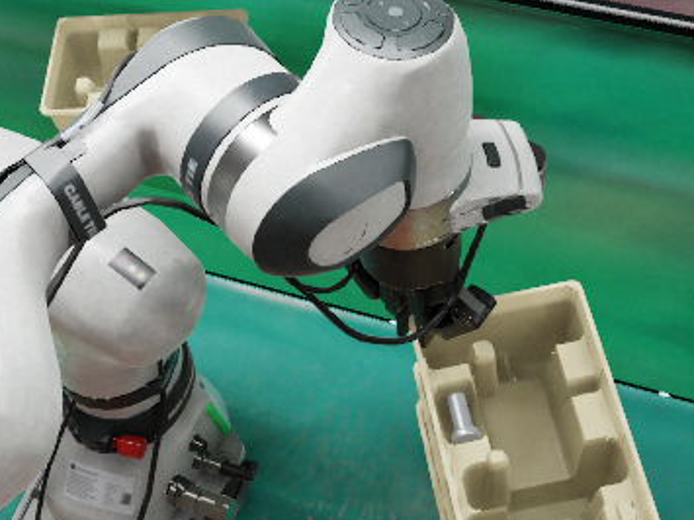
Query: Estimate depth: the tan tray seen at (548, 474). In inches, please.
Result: 38.7 inches.
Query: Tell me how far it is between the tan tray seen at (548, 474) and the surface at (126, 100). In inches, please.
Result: 18.3 inches.
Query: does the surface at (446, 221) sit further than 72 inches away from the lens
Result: No.
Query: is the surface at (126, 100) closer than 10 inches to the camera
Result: No.
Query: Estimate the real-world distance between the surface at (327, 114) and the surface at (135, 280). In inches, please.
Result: 9.1 inches.
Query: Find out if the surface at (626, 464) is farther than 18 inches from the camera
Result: Yes.
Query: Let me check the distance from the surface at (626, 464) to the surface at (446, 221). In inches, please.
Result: 10.1 inches.
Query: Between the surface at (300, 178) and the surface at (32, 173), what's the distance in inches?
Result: 6.3 inches.
